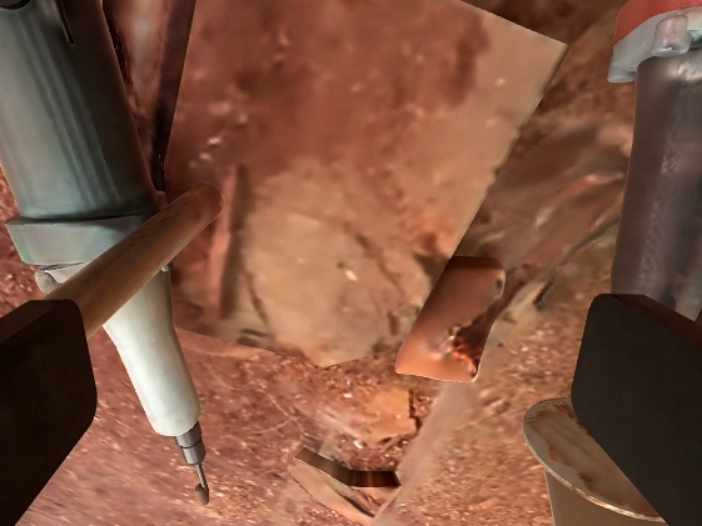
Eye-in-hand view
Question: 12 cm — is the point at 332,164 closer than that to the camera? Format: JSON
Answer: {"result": false}

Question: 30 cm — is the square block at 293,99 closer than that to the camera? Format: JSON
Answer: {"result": true}

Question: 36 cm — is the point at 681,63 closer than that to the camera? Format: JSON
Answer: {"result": true}

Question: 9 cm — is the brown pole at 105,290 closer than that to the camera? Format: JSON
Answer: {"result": false}

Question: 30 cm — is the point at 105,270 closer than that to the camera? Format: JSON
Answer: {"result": true}

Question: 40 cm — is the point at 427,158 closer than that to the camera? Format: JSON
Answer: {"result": true}

